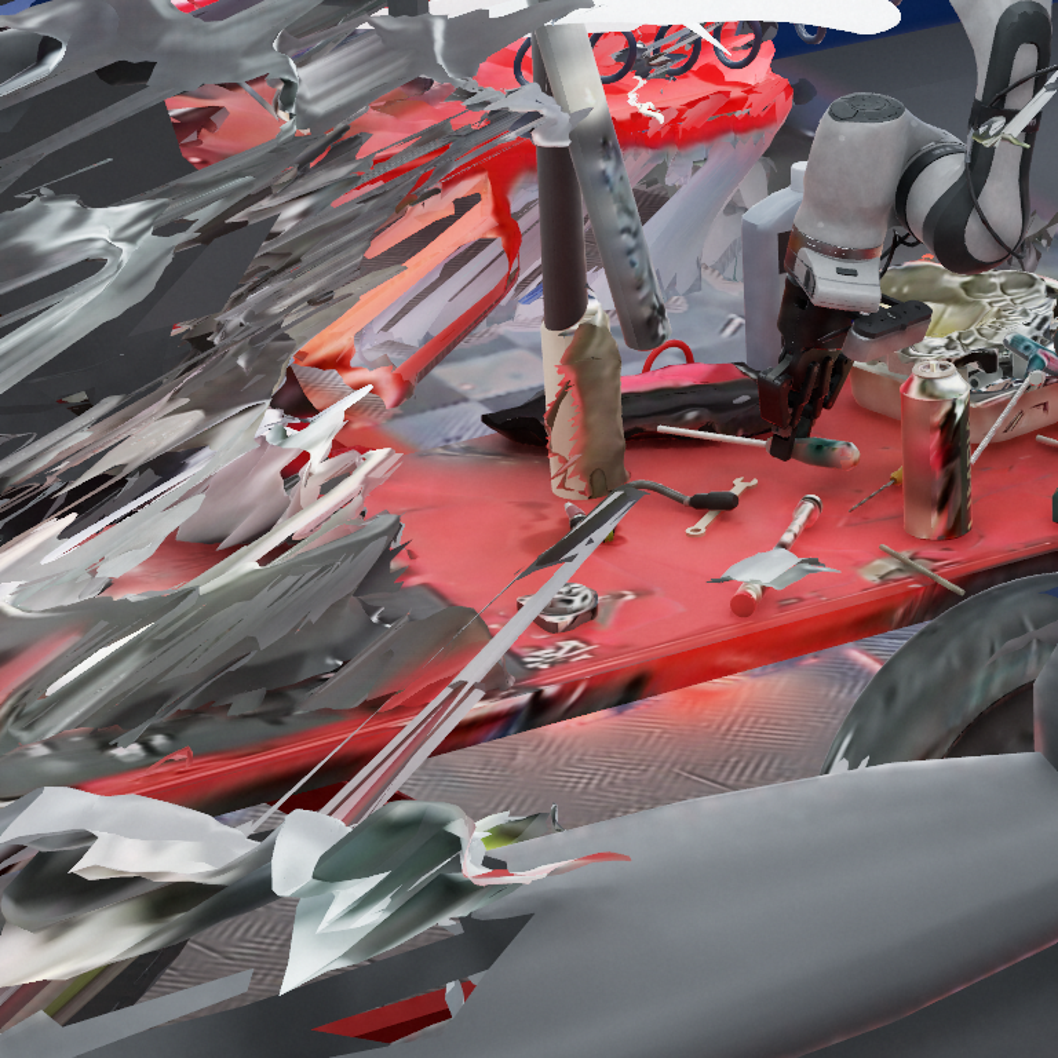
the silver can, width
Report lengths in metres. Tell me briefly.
About 0.06 m.

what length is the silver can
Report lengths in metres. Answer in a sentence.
I'd say 0.16 m.

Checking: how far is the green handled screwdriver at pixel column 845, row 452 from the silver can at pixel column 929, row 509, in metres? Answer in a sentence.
It comes to 0.14 m.

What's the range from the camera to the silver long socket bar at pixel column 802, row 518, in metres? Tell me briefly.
3.92 m from the camera.

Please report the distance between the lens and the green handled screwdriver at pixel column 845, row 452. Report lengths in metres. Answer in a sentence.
The green handled screwdriver at pixel column 845, row 452 sits about 3.98 m away.

